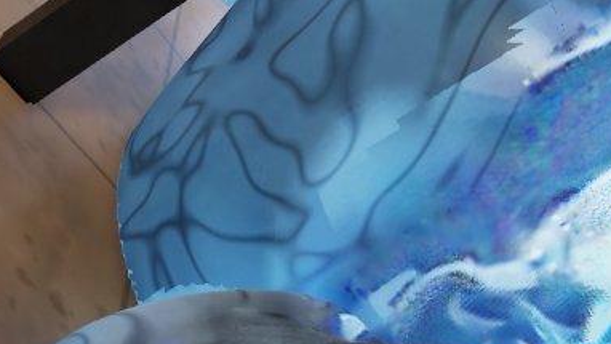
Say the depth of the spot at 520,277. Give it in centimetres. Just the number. 71.6
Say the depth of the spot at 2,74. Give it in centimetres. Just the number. 83.5
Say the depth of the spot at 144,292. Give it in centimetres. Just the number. 82.8
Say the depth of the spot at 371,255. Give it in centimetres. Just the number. 68.2
